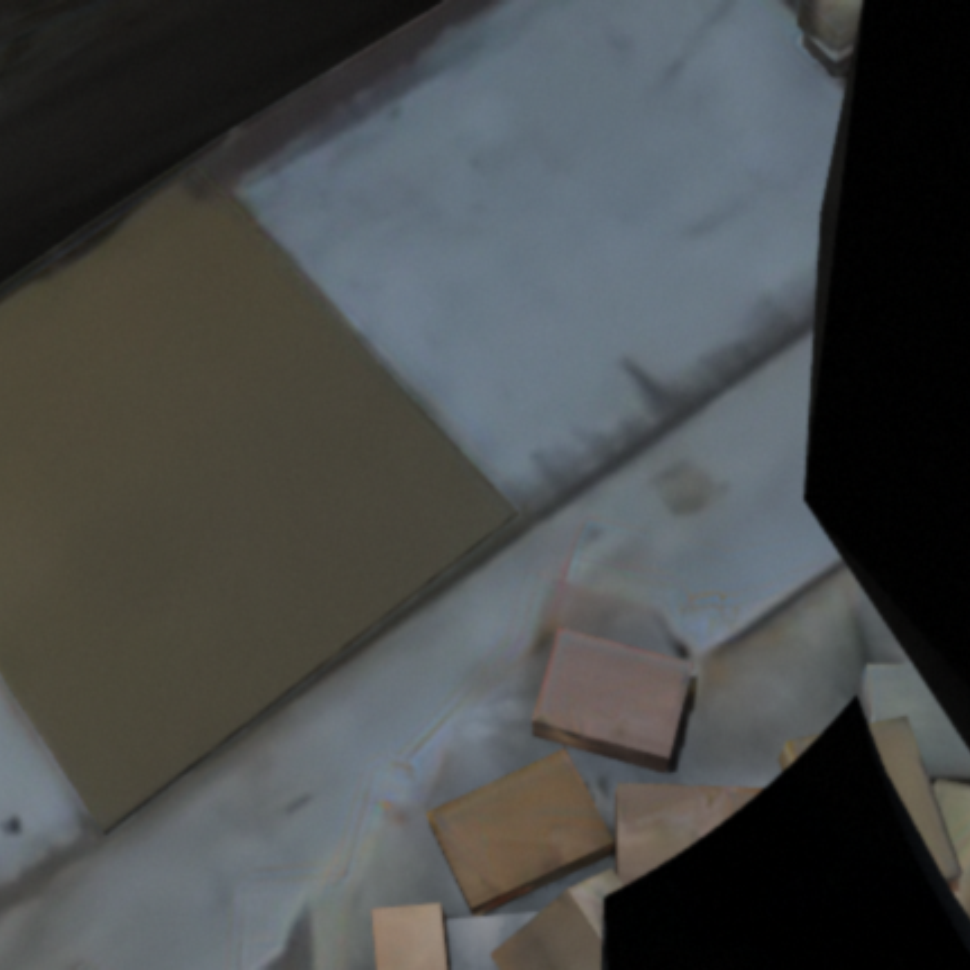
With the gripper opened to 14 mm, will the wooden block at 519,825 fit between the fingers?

No

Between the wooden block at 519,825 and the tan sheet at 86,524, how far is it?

131 mm

